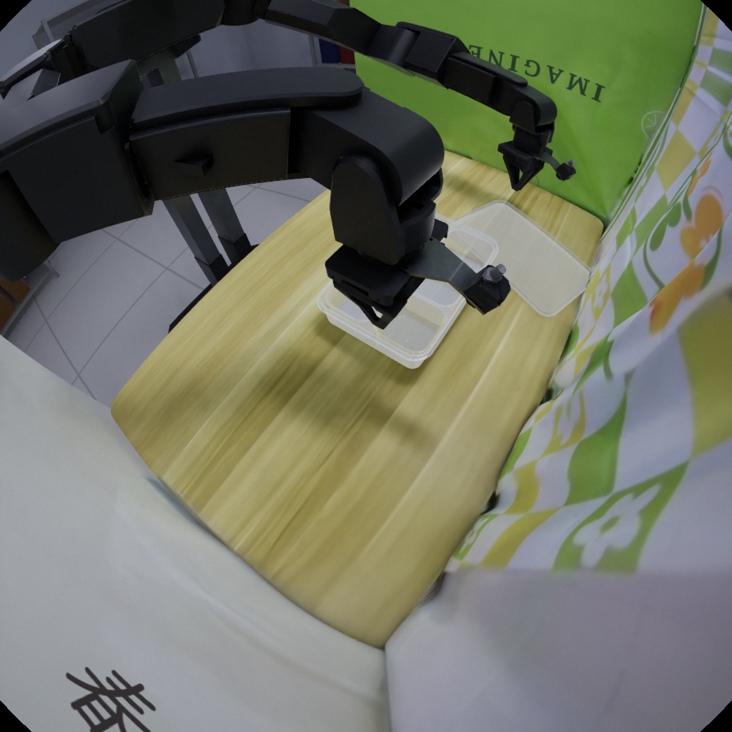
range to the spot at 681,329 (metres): 0.122
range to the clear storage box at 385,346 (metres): 0.449
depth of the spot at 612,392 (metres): 0.207
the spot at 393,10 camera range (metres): 0.488
